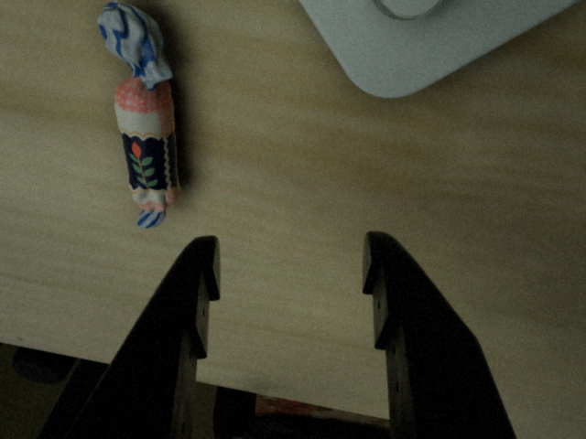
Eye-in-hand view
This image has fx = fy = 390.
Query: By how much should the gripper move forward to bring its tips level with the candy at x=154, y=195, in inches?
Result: About 1.3 in along the axis.
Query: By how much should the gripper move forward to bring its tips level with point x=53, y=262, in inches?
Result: About 2.0 in along the axis.
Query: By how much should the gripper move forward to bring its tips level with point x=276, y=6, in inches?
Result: About 1.7 in along the axis.
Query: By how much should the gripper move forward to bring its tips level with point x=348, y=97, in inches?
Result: About 1.5 in along the axis.
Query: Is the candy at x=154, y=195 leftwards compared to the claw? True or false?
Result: True
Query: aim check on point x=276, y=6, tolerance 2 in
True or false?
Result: True
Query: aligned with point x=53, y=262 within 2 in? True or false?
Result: False
